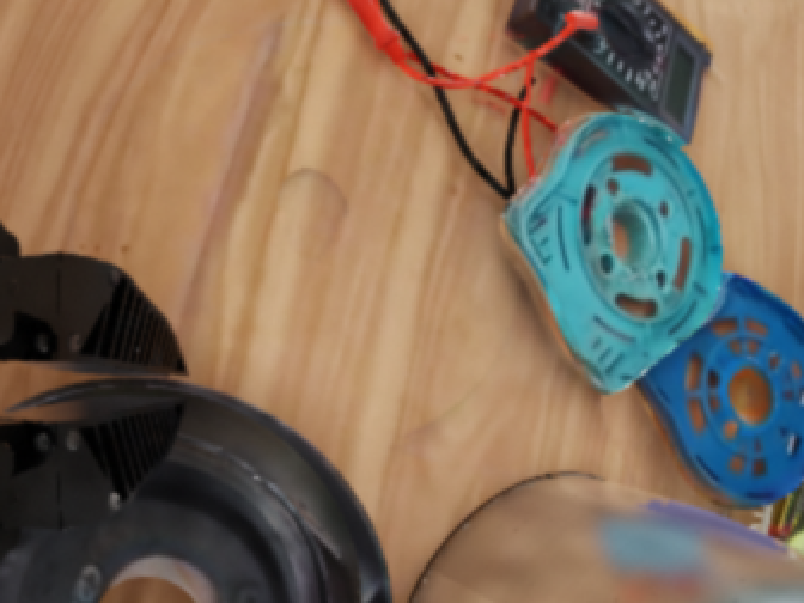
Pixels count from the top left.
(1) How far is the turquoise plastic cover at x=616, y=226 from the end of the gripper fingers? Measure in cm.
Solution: 22.4
